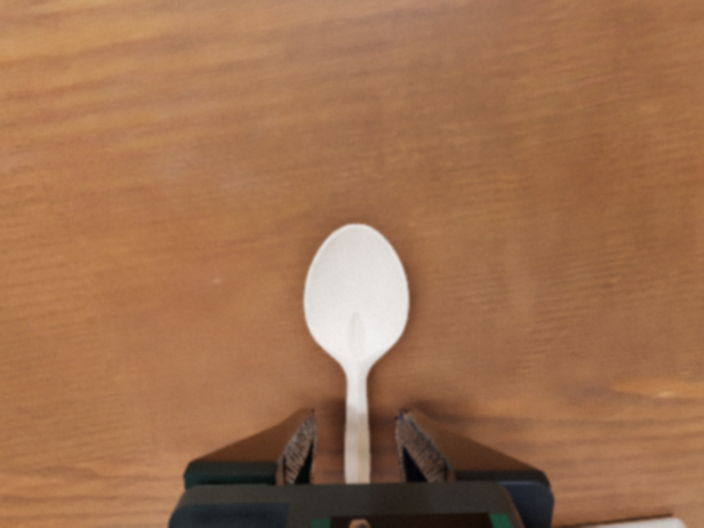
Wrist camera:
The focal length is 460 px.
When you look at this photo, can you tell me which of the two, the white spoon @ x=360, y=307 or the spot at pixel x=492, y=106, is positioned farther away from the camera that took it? white spoon @ x=360, y=307
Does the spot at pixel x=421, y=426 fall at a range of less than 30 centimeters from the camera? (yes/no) Yes
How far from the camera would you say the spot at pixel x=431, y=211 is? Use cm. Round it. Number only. 16
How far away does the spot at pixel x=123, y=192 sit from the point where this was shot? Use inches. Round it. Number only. 6
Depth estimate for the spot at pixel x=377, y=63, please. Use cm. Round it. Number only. 14
